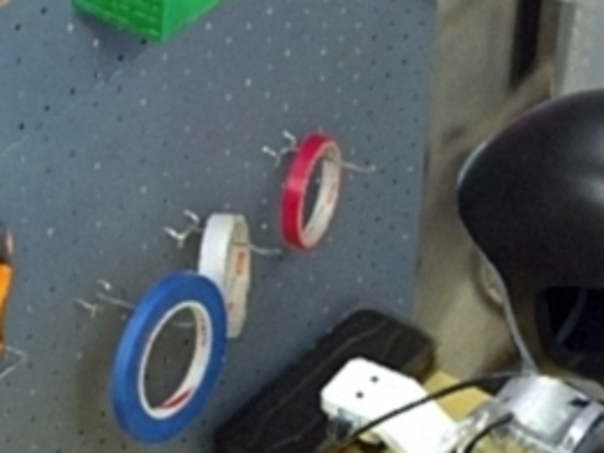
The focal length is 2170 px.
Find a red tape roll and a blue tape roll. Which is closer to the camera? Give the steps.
Red tape roll: at (290, 206), depth ≈ 163.4 cm
Blue tape roll: at (183, 290), depth ≈ 148.4 cm
Comparison: 148.4 < 163.4
Closer: blue tape roll
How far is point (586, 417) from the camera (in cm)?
138.2
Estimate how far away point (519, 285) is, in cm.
101.7
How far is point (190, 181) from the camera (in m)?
1.586
